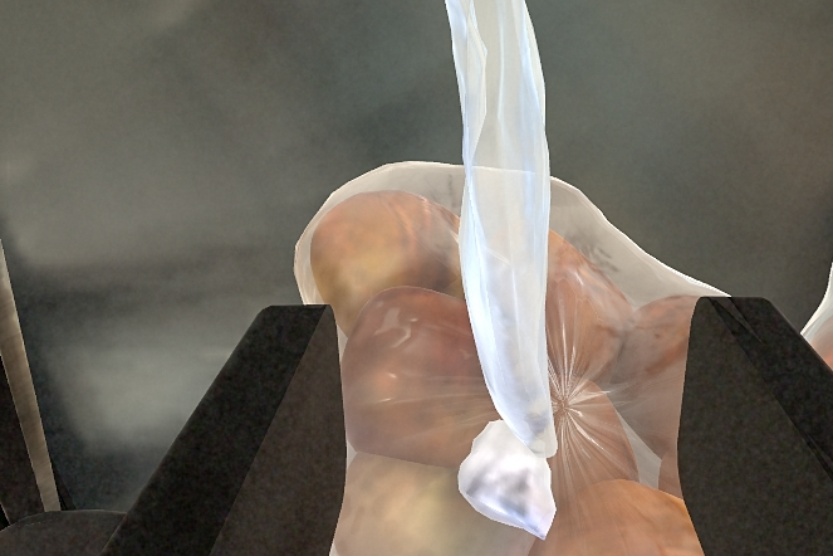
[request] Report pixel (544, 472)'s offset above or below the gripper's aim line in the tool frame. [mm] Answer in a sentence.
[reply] It's 68 mm down in the gripper's frame.
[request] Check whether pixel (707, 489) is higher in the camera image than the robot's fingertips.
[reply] No.
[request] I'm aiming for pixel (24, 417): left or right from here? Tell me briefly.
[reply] Should be left.
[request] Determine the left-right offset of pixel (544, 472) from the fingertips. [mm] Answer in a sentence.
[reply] It's 11 mm right.
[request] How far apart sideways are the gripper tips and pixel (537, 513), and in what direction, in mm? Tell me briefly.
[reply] Close to 9 mm right.
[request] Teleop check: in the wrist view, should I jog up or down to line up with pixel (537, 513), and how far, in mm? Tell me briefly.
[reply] Looks like 74 mm down.
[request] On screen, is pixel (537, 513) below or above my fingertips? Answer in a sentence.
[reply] Pixel (537, 513) appears below the fingertips in the photo.
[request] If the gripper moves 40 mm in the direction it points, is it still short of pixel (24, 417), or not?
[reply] yes
